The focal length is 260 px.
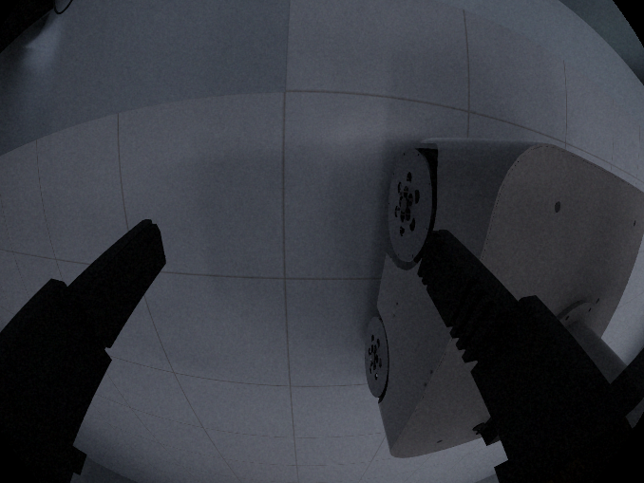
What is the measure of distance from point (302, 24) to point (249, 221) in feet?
1.407

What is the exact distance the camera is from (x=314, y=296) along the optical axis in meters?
0.600

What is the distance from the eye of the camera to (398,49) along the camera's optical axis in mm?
408

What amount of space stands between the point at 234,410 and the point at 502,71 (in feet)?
4.373

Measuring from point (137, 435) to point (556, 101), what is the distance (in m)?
2.407

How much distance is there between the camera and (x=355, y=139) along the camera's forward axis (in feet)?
1.563

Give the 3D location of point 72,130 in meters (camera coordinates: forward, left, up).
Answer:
(0.403, 0.655, 0.282)

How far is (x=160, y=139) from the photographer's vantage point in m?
0.446

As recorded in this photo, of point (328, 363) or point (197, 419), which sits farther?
point (197, 419)

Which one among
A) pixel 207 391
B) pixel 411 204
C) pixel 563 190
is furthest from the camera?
pixel 207 391

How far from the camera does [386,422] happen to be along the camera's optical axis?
40.1 cm

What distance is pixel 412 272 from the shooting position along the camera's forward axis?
1.201 feet

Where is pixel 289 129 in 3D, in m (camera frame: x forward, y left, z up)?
(0.463, 0.063, 0.216)

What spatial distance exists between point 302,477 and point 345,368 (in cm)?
116.0

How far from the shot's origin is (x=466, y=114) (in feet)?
1.510

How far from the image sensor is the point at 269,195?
50.8cm

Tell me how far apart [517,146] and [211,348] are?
0.797 m

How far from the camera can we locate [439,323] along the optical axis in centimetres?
27.5

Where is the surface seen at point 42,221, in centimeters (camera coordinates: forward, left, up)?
(48.0, 90.8, 4.9)

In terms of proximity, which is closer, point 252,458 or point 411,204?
point 411,204

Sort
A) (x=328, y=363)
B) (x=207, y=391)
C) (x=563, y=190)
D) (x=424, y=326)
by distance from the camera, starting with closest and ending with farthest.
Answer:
1. (x=563, y=190)
2. (x=424, y=326)
3. (x=328, y=363)
4. (x=207, y=391)

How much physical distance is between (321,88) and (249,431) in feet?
3.928
